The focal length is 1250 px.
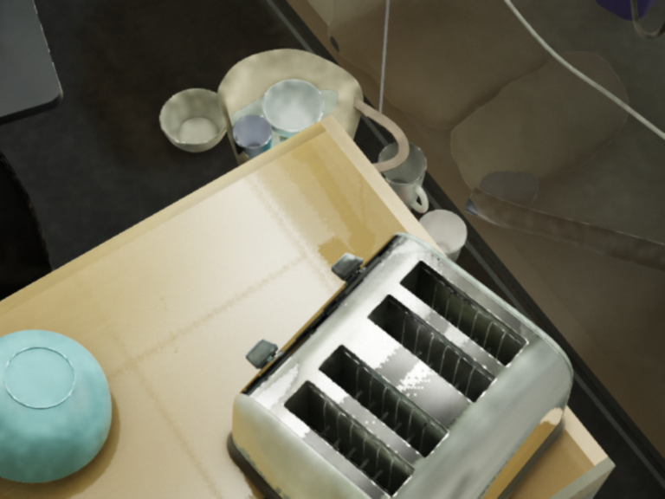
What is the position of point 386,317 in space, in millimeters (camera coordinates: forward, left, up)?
(1313, -57, -71)

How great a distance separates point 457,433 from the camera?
46.82 inches

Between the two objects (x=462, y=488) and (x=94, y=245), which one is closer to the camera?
(x=462, y=488)

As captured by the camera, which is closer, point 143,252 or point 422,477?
point 422,477

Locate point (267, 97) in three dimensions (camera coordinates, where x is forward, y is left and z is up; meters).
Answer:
(2.278, 0.119, 0.276)

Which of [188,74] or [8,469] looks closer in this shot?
[8,469]

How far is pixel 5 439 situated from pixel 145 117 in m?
1.32

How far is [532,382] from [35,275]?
26.72 inches

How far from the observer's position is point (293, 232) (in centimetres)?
148.4

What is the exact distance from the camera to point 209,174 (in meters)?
2.45

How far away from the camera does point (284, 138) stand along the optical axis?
232.4 cm

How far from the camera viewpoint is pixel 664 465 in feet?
7.17

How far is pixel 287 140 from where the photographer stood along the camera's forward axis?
154.2cm

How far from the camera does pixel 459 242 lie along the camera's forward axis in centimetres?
231.6

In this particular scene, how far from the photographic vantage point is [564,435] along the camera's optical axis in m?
1.37

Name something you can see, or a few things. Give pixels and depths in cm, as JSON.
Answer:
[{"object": "toaster", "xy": [394, 331], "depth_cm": 132.6}, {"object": "small bowl", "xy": [289, 111], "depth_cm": 231.7}]

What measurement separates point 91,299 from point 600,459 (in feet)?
1.97

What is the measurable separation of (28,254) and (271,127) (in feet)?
2.54
